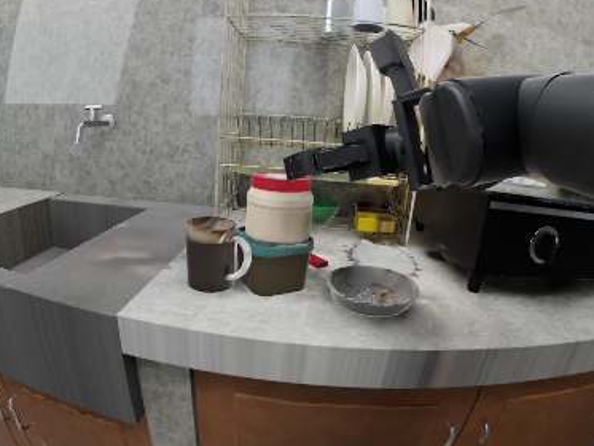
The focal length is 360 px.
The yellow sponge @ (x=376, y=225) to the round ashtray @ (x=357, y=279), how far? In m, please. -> about 0.269 m
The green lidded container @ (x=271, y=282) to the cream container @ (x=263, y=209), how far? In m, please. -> about 0.098 m
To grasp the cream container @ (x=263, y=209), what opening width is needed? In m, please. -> about 0.086 m
